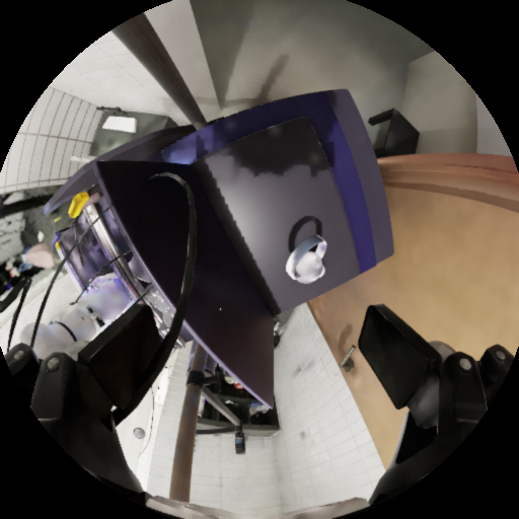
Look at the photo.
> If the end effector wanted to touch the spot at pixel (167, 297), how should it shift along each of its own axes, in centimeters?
left: 8.2, then down: 2.9, then forward: 6.9
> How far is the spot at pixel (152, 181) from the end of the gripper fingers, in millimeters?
197
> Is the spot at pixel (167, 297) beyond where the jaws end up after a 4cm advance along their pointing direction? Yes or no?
Yes.
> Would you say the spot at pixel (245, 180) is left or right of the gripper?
left
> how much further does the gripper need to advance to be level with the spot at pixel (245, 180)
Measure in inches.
11.5
